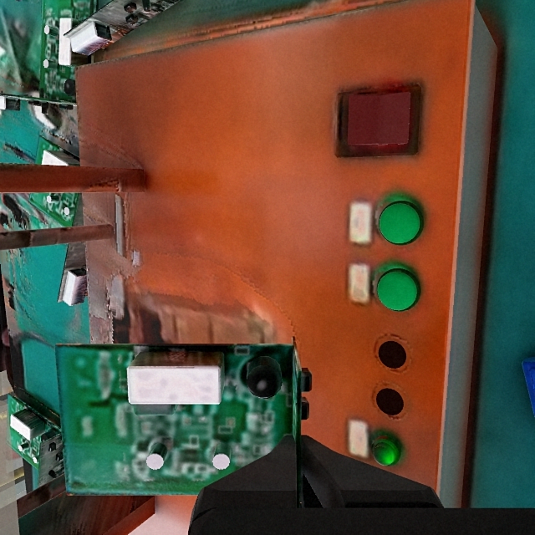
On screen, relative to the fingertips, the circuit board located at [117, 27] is higher.
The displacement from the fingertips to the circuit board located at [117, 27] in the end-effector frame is 110mm to the left, 196mm up and 187mm forward.
